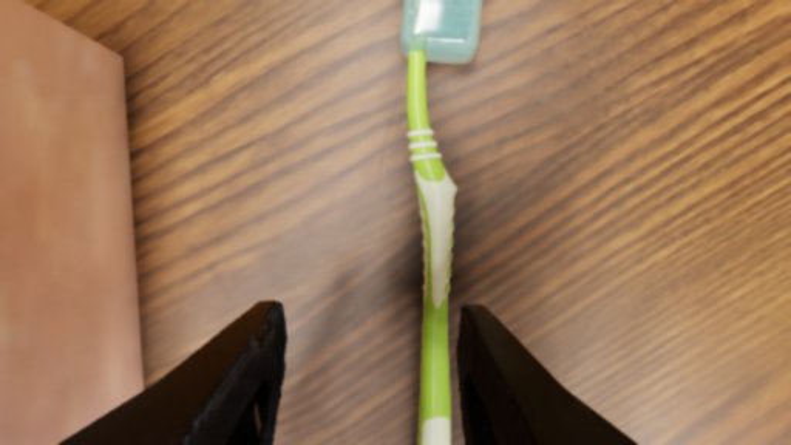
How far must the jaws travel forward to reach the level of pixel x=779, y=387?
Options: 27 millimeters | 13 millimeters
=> 27 millimeters
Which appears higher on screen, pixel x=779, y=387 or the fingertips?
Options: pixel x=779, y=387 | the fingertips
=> the fingertips
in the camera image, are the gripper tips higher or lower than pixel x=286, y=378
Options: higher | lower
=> higher
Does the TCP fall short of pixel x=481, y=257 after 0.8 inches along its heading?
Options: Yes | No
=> Yes
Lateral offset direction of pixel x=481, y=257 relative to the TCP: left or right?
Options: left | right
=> right
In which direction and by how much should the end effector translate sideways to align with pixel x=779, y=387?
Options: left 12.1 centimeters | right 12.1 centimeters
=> right 12.1 centimeters
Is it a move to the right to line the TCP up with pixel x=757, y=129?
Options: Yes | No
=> Yes
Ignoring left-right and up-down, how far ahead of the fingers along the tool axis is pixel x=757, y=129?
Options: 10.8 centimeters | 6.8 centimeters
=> 6.8 centimeters
